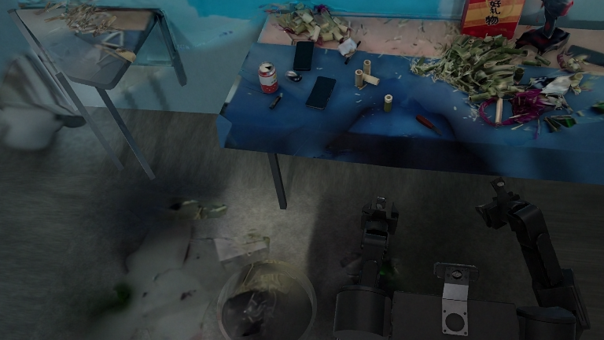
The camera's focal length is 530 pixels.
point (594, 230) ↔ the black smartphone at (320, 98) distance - 1.4 m
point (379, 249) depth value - 1.5 m
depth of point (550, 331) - 1.1 m
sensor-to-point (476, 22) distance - 2.0 m
